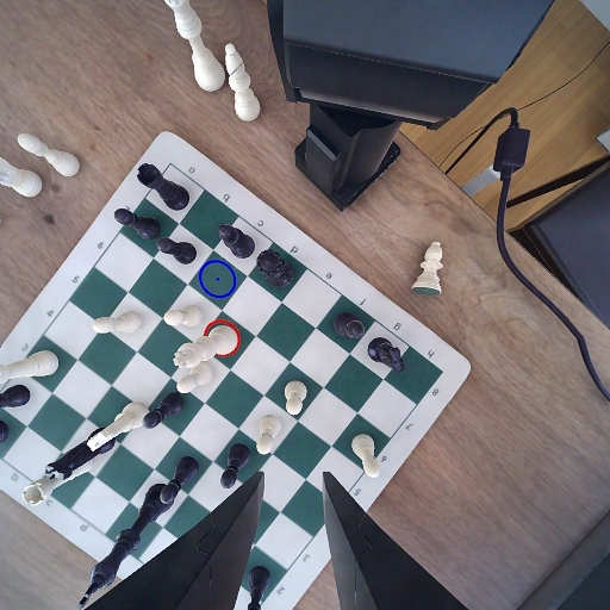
Relative to my fingertips, how far to the side is the white pawn located at (266, 439)? In cm, please.
Left by 2.4 centimeters

What's the left-right and up-down distance between where the gripper is pointing and the black pawn located at (176, 402)? In cm, please.
Left by 10.7 centimeters; up by 0.3 centimeters

Test item: indicate whether the black cable is located left or right of the gripper.
Right

Is point (178, 373) left or right of the gripper, and by how much? In cm, please.
Left by 10.9 centimeters

Camera view: point (442, 524) left or right of the gripper?
Right

